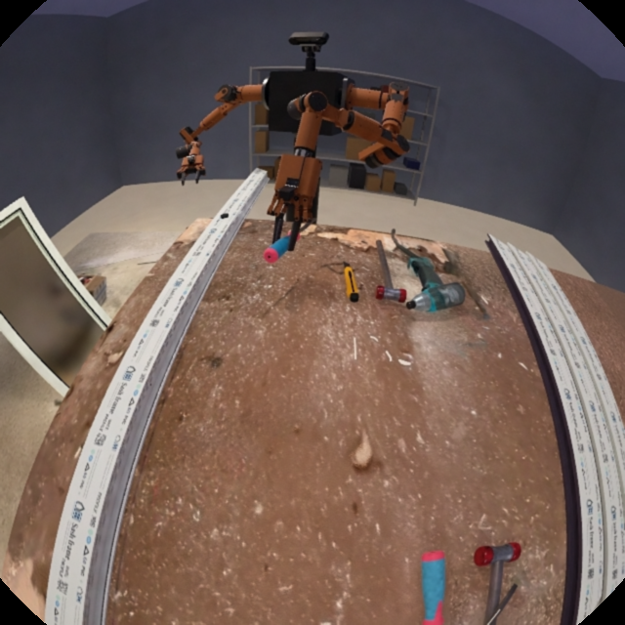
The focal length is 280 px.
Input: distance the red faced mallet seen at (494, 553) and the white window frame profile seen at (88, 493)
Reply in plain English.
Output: Taking depth into account, the red faced mallet seen at (494, 553) and the white window frame profile seen at (88, 493) are 57.6 centimetres apart.
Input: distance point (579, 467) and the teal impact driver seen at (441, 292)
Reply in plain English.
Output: Taking depth into account, point (579, 467) and the teal impact driver seen at (441, 292) are 49.0 centimetres apart.
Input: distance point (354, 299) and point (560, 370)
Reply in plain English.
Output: Taking depth into account, point (354, 299) and point (560, 370) are 52.5 centimetres apart.
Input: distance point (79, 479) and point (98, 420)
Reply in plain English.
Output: Taking depth into account, point (79, 479) and point (98, 420) are 10.5 centimetres apart.
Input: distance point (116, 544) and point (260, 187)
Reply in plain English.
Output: Taking depth into account, point (116, 544) and point (260, 187) are 128.9 centimetres apart.
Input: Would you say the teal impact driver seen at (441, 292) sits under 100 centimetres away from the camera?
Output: yep
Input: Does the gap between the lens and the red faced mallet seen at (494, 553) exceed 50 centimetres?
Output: nope
